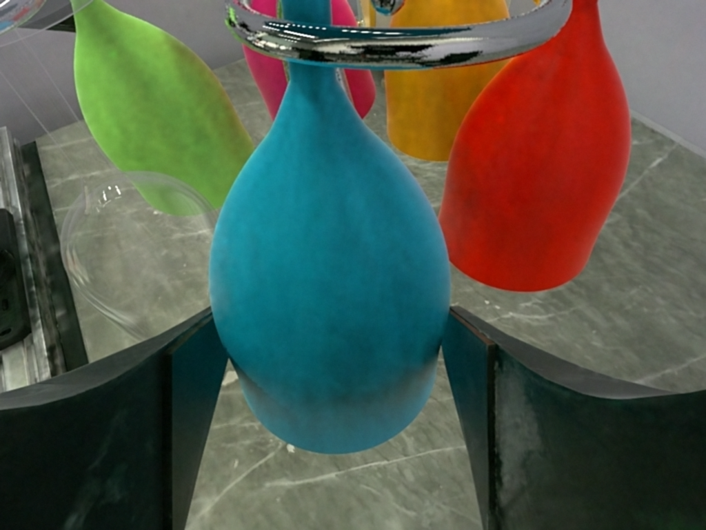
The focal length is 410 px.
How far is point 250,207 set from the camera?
93 mm

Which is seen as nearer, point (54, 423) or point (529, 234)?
point (54, 423)

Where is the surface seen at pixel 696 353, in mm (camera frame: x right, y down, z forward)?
(304, 79, 363)

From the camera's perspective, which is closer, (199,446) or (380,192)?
(380,192)

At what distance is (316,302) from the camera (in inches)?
3.68

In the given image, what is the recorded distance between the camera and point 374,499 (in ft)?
1.04

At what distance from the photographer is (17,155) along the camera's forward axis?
0.60m

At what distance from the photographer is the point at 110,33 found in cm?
18.4

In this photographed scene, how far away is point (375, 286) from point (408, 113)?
189 mm

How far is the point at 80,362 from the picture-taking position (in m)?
0.42

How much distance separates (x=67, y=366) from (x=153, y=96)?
0.35m

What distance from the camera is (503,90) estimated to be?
16.3 cm

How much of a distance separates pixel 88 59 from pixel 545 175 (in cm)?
20.8

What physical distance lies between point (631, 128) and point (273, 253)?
0.60 metres

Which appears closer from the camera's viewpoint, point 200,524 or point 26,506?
point 26,506

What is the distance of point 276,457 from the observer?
34.0 centimetres

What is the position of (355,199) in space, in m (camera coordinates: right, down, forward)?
(0.001, -0.014, 0.088)
